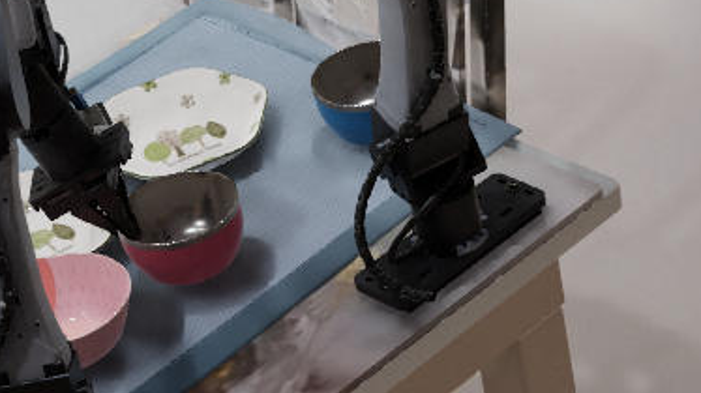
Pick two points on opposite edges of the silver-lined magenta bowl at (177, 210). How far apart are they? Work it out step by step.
Real size: about 11.5 cm
Edges: (123, 248), (241, 208)
Size in the image = sqrt((241 - 123)^2 + (248 - 208)^2) = 125 px
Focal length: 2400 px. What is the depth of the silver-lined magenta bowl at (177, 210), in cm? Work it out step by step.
Depth = focal length * real size / size in the image = 2400 * 11.5 / 125 = 220.8 cm
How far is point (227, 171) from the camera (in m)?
2.417
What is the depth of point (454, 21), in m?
2.493
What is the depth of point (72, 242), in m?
2.359
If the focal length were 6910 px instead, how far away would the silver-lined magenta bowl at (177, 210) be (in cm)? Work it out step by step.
Depth = focal length * real size / size in the image = 6910 * 11.5 / 125 = 635.7 cm
